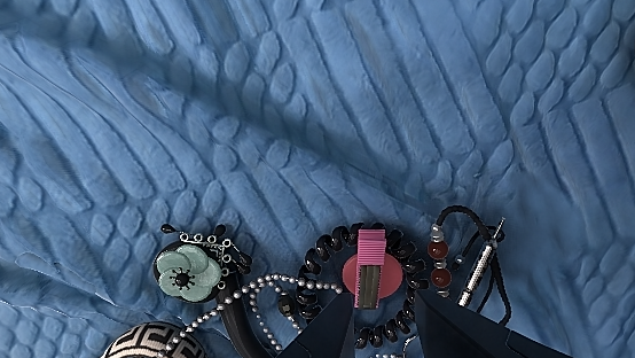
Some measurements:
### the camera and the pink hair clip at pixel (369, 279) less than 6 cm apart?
No.

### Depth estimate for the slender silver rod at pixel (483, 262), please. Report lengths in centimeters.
Maybe 12.3 cm.

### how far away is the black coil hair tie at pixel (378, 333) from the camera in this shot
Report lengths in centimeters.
Around 13.2 cm.

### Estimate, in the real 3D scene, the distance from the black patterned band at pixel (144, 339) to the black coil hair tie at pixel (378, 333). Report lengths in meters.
It's about 0.095 m.

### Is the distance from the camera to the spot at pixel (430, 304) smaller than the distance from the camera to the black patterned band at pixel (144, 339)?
Yes.

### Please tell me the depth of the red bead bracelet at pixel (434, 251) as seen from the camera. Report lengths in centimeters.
Around 12.5 cm.

